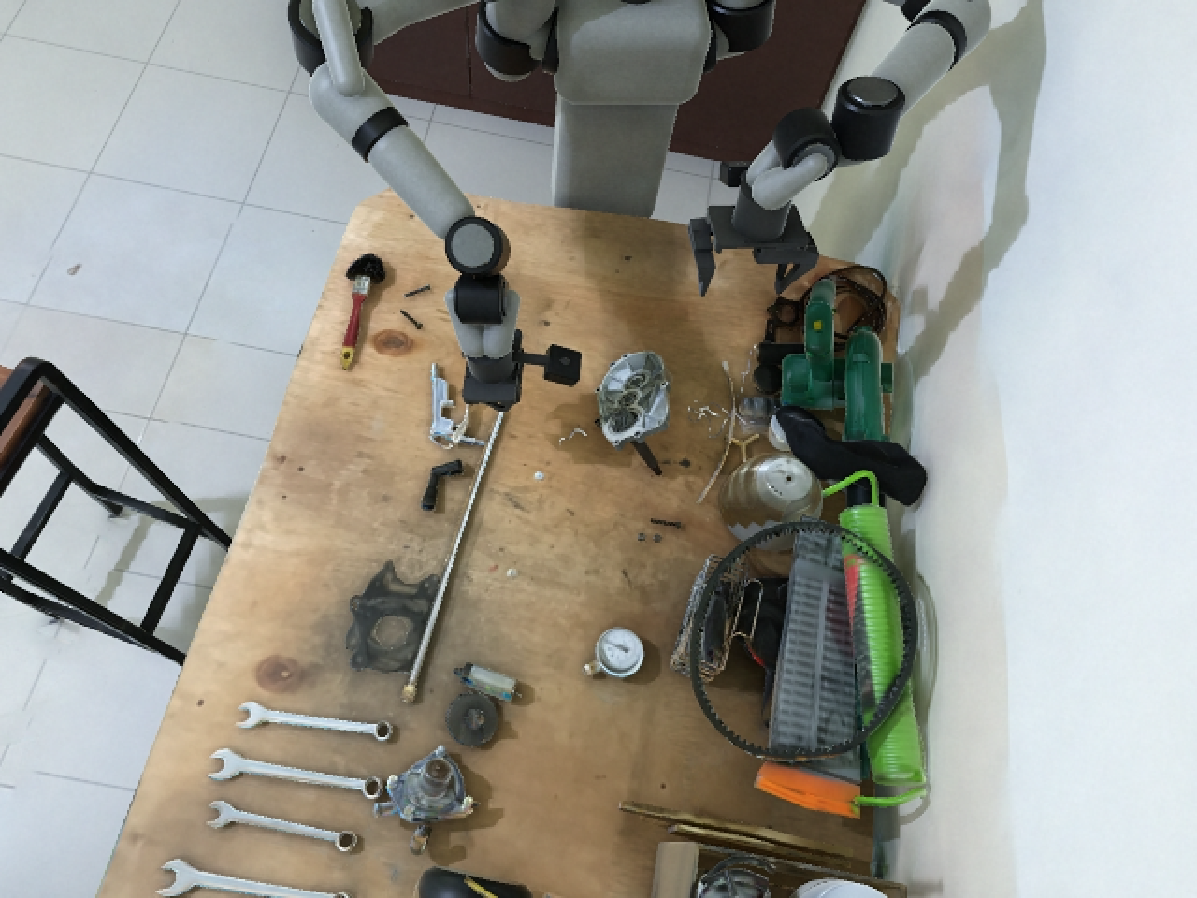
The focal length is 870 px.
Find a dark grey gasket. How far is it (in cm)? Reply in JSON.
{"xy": [378, 603], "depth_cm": 110.8}
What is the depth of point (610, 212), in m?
1.43
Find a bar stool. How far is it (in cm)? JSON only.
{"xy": [27, 429], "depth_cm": 119.7}
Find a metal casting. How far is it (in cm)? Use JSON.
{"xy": [636, 388], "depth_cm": 122.3}
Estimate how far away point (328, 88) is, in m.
0.92
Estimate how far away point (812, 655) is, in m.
1.03
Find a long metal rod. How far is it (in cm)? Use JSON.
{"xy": [404, 696], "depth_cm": 105.2}
